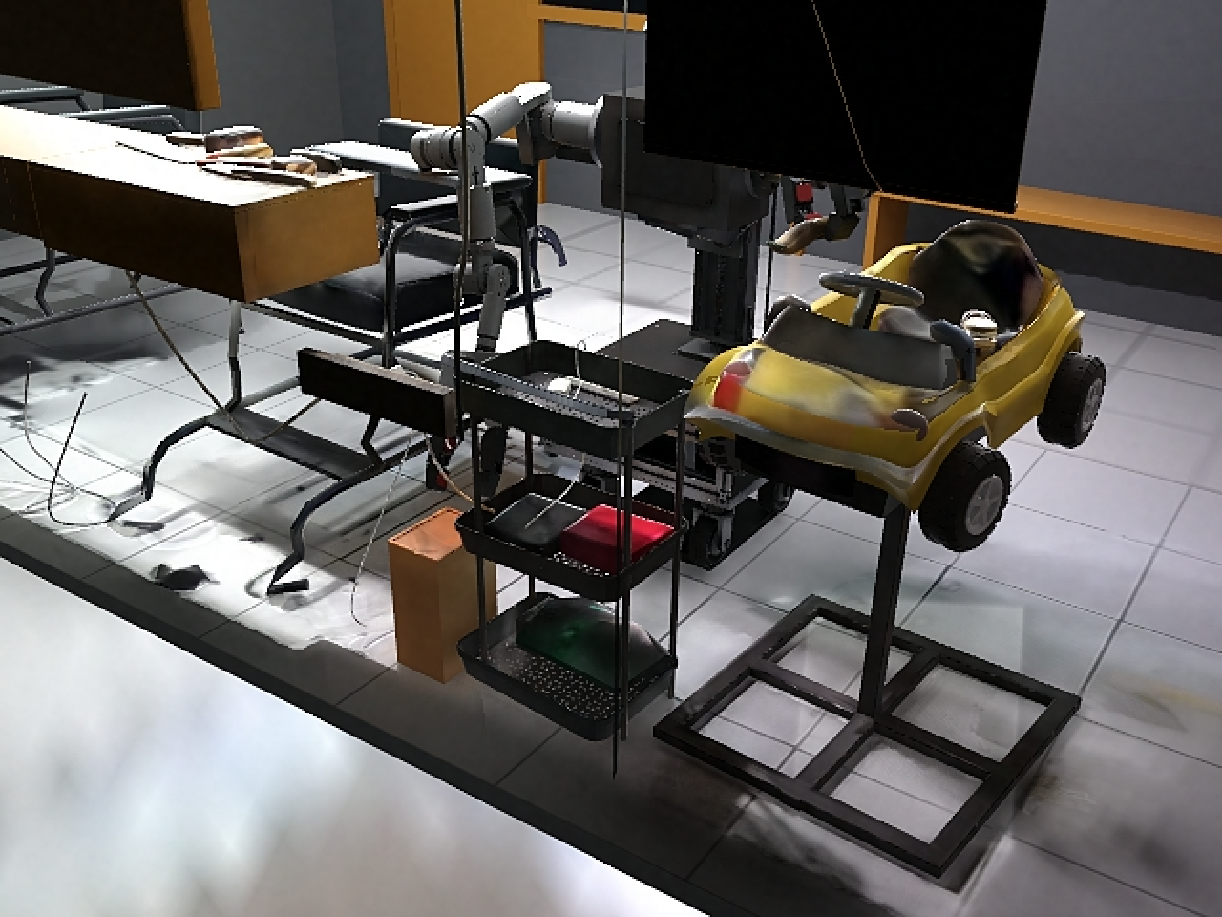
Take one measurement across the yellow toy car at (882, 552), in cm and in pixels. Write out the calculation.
True size ≈ 104.5 cm
Endpoints: (855, 838), (912, 244)
Apparent size = √((912 - 855)² + (838 - 244)²) = 597 px
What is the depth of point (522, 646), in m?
2.451
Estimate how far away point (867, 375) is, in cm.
173.7
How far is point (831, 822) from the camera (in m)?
2.075
